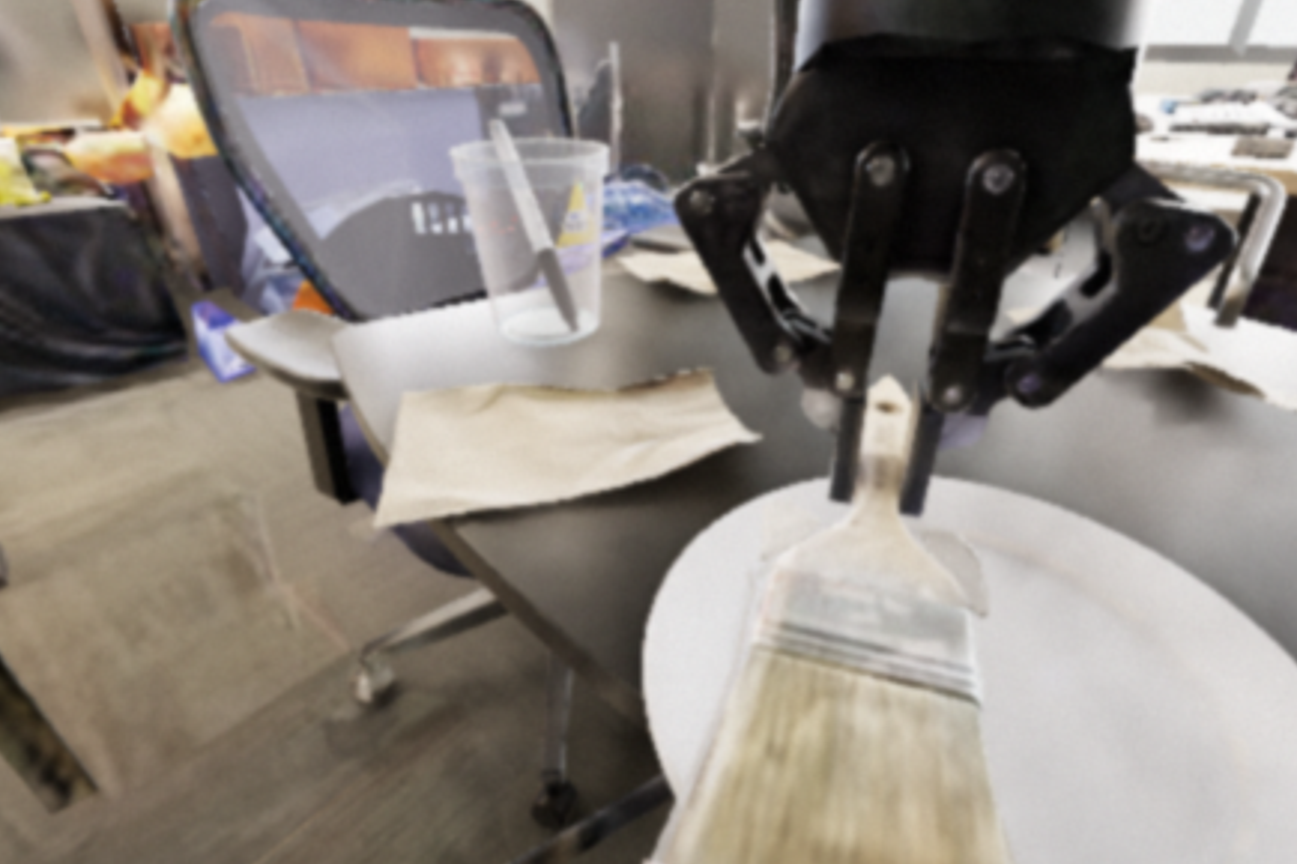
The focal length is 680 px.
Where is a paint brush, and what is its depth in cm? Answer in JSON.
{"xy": [820, 719], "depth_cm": 13.5}
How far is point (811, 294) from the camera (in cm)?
51.8
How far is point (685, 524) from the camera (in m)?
0.272
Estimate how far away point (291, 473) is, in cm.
157.2
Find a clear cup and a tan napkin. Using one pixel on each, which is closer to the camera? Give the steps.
Clear cup: pixel (554, 258), depth ≈ 39.8 cm
Tan napkin: pixel (509, 437), depth ≈ 32.5 cm
Comparison: 32.5 < 39.8
Closer to the camera: tan napkin
